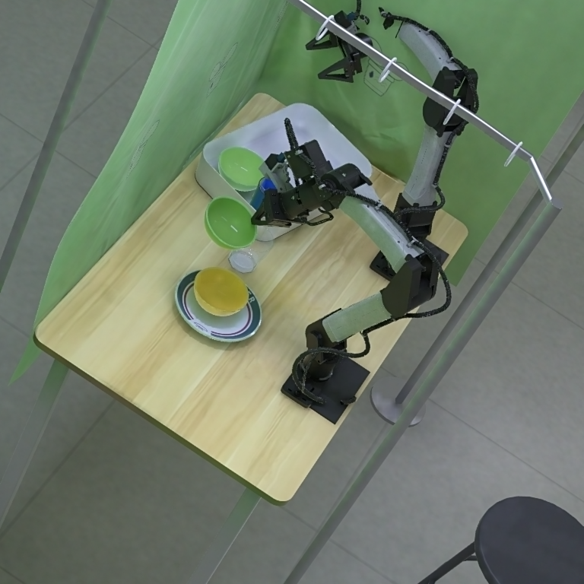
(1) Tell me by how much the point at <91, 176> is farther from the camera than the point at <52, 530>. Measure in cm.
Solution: 78
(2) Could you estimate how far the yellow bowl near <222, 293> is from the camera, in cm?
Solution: 367
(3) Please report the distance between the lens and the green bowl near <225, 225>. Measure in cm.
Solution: 357
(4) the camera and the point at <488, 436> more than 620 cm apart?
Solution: no
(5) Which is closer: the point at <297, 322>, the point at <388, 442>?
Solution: point at <388, 442>
